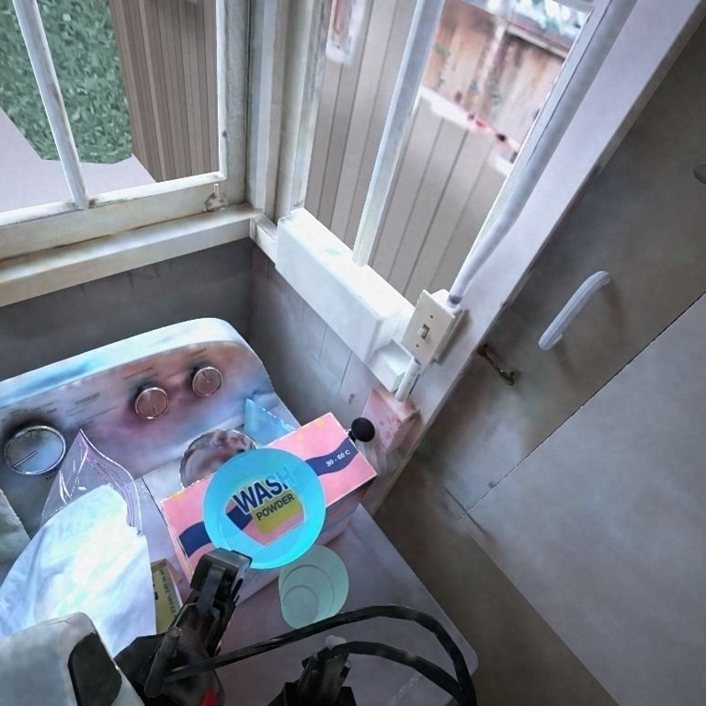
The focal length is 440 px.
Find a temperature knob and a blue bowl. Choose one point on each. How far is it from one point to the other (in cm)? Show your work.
Temperature knob: at (154, 397), depth: about 64.0 cm
Blue bowl: at (308, 493), depth: about 47.3 cm
Difference in the image plane: about 25.1 cm
Depth difference = 64.0 - 47.3 = 16.7 cm
Total distance = sqrt(difference in the image plane^2 + depth difference^2) = sqrt(25.1^2 + 16.7^2) = 30.1 cm
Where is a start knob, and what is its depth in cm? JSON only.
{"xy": [207, 385], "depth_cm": 68.4}
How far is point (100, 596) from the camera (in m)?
0.45
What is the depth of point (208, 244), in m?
0.86
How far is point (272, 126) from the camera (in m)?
0.76
